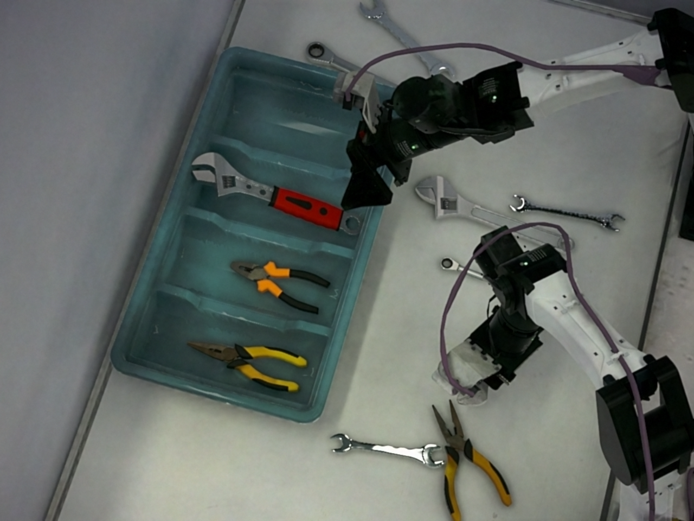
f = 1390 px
Camera-to-silver open end wrench at pixel column 526, row 203 range?

2.06 meters

what is distance of the large silver ratchet ring wrench at pixel column 322, row 59 to the camera

2.14 meters

Which of pixel column 685, row 242 or pixel column 59, row 337 is the shorter distance from the camera?

Pixel column 59, row 337

